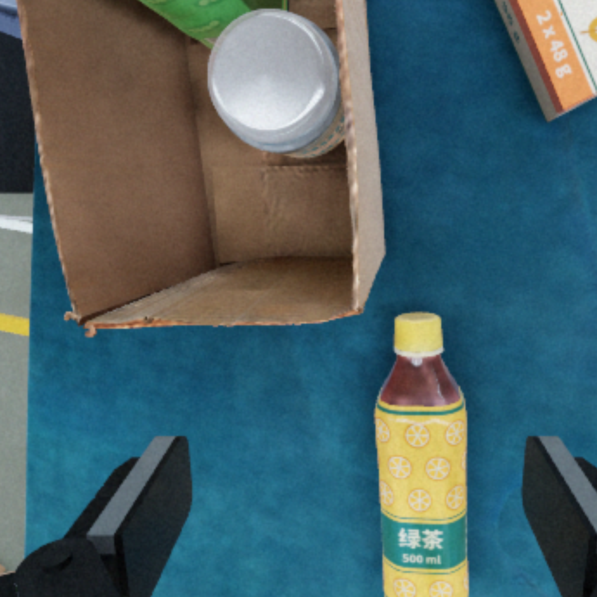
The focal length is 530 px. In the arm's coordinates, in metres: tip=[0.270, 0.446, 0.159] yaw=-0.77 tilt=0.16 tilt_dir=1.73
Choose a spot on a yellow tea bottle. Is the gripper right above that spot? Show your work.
Yellow tea bottle: at (430, 596)
Where the gripper would land: (401, 294)
Error right in the picture ≈ 0.023 m
Error up in the picture ≈ -0.184 m
Picture right, in the arm's axes = (cos(yaw), sin(yaw)) = (cos(-0.77), sin(-0.77)) = (0.718, -0.696)
Picture up, in the arm's axes = (-sin(yaw), cos(yaw)) = (0.696, 0.718)
Move = error right × picture right + error up × picture up = 0.023 × (0.718, -0.696) + (-0.184) × (0.696, 0.718) = (-0.112, -0.148) m
New position = tip + move = (0.270, 0.446) + (-0.112, -0.148) = (0.158, 0.298) m
Distance to move = √((-0.112)² + (-0.148)²) = 0.186 m
Lined up (within 0.02 m)? 0.186 ≥ 0.02, so no
